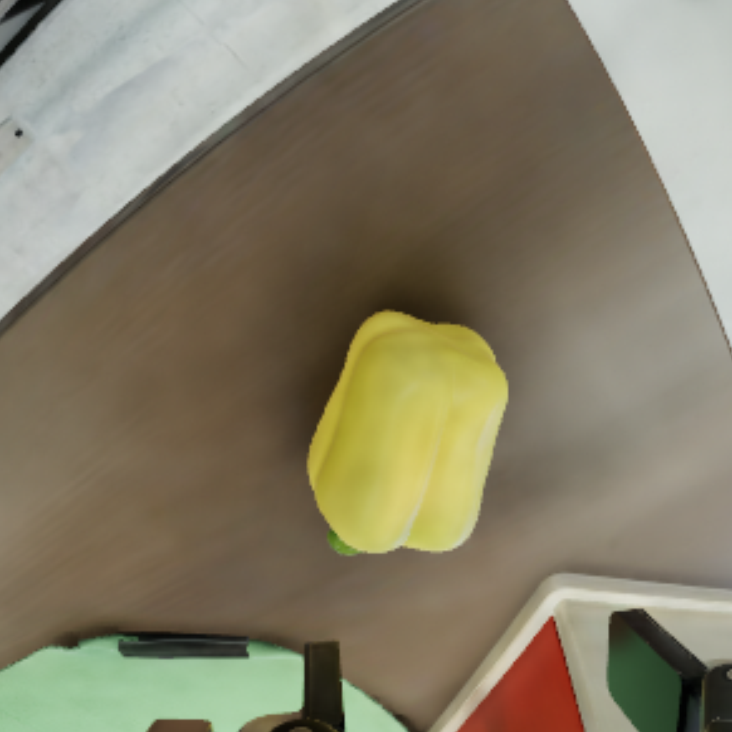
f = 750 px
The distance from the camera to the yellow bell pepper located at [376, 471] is 18 centimetres.
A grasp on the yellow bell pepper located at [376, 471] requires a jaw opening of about 4 centimetres.
